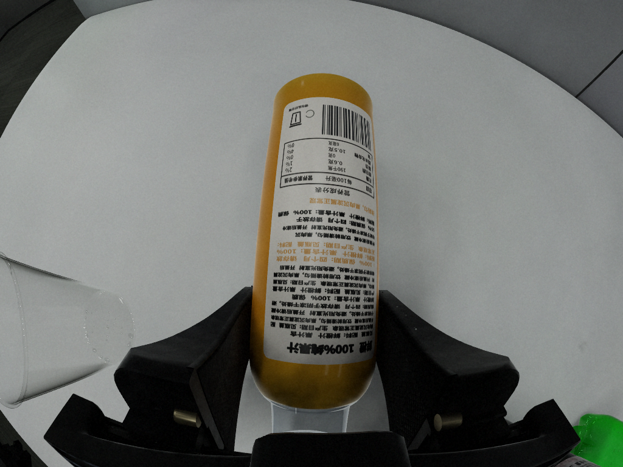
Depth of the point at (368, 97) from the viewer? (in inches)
4.8 in

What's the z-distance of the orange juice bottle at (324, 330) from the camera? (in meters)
0.086 m

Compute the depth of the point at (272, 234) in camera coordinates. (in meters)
0.100 m

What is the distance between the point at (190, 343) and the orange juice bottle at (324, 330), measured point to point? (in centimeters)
4.2 cm

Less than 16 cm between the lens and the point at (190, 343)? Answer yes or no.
yes

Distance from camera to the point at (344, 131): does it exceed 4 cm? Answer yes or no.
yes

